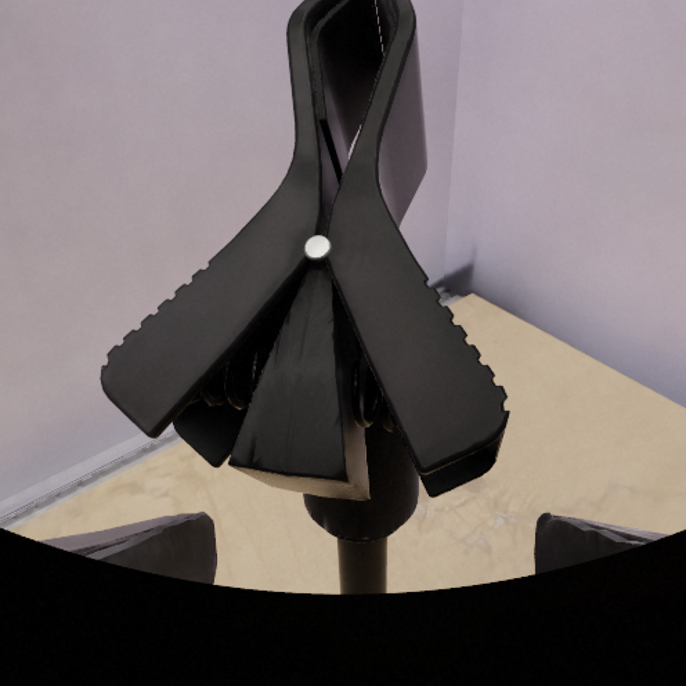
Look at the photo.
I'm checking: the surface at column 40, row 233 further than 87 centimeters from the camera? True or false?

false

